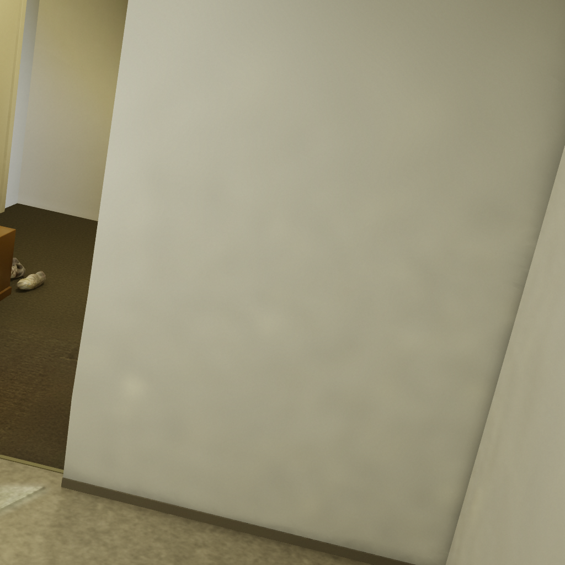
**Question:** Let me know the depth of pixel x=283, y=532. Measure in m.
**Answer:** 3.18

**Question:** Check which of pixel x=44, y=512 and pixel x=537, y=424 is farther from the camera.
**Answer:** pixel x=44, y=512

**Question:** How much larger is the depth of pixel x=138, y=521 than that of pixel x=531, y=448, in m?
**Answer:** 0.87

